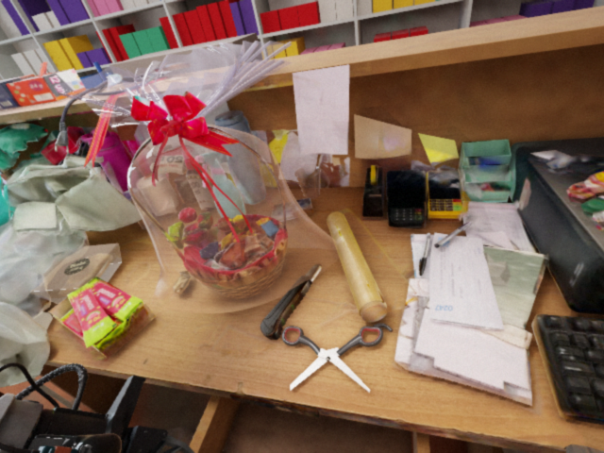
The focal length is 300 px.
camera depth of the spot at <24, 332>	52.6 cm
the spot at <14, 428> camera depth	23.2 cm
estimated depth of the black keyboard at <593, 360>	35.2 cm
